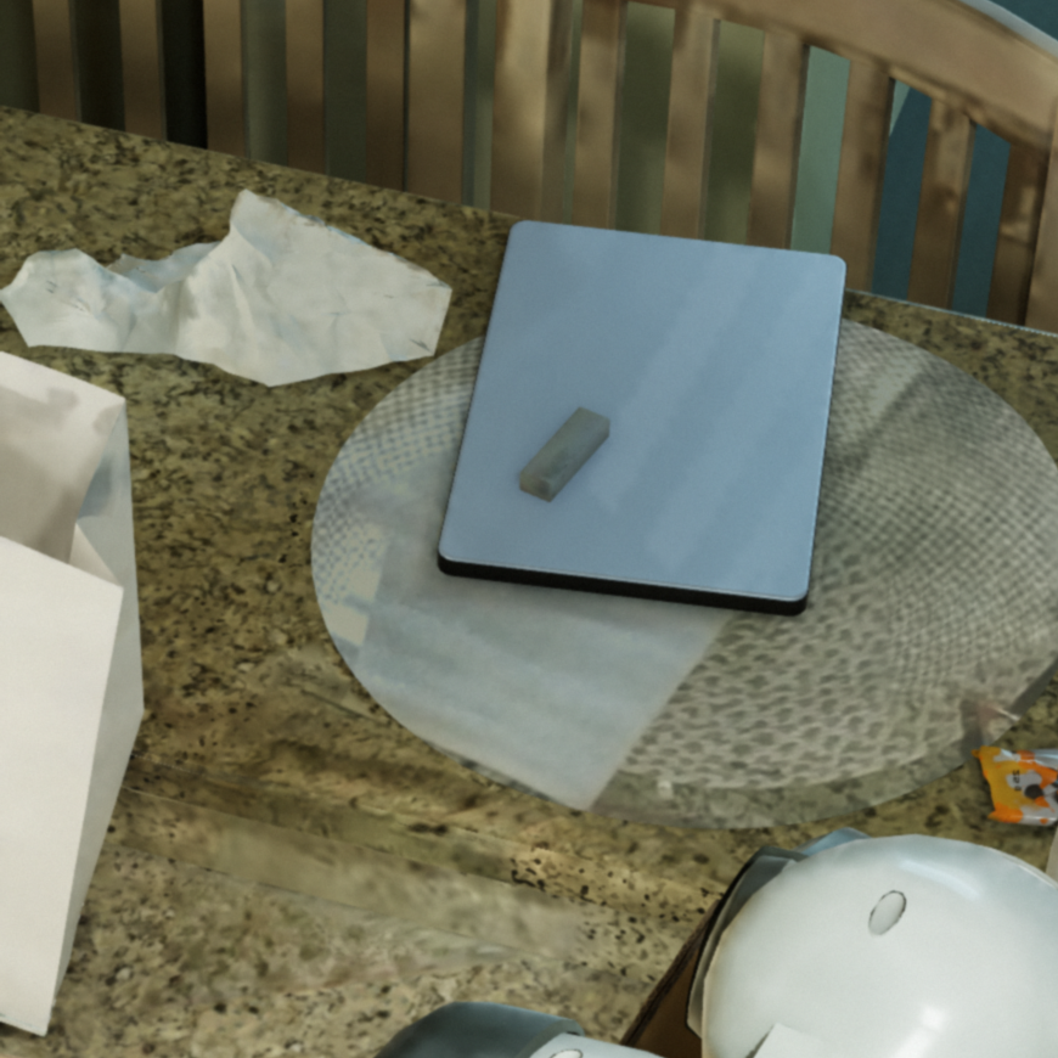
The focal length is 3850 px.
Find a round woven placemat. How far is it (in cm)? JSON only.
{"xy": [892, 608], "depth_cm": 206.4}
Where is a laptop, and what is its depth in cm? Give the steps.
Location: (729, 414)
Edge pixels: (472, 395), (826, 437)
Span in the image = √((826 − 472)² + (437 − 395)²) = 356 px
Real span ≈ 20.0 cm
Depth = focal length × real span ÷ span in the image = 3850 × 20.0 ÷ 356 = 216.3 cm
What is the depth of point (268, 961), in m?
2.02
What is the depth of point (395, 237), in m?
2.29
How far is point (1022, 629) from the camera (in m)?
2.06
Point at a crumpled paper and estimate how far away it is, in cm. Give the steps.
Location: (271, 320)
Edge pixels: (43, 251), (443, 318)
Span in the image = √((443 − 43)² + (318 − 251)²) = 406 px
Real span ≈ 22.8 cm
Depth = focal length × real span ÷ span in the image = 3850 × 22.8 ÷ 406 = 216.2 cm
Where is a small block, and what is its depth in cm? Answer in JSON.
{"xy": [542, 467], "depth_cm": 209.4}
